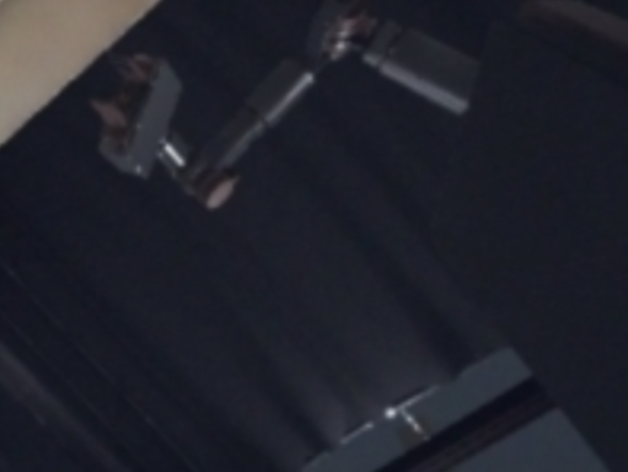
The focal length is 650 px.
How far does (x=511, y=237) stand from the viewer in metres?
0.066

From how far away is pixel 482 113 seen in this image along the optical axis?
67 millimetres

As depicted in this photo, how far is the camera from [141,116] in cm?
80.2

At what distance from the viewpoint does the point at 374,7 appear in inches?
69.63

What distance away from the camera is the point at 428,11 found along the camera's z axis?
5.799 ft

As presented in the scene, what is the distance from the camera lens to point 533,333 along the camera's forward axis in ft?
0.212

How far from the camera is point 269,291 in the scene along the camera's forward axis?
1.974 metres
